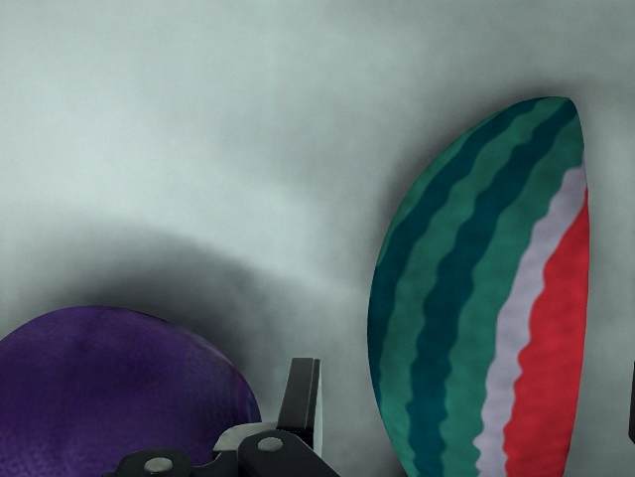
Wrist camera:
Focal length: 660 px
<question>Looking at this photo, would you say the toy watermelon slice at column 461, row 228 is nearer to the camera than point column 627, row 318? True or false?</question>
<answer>True</answer>
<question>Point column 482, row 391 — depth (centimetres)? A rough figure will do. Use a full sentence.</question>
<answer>The z-distance from the camera to point column 482, row 391 is 16 cm.</answer>
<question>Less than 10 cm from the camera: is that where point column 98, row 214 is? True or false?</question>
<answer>False</answer>
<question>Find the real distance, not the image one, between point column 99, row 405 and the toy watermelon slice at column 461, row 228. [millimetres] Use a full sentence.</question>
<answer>As the crow flies, point column 99, row 405 to the toy watermelon slice at column 461, row 228 is 93 mm.</answer>
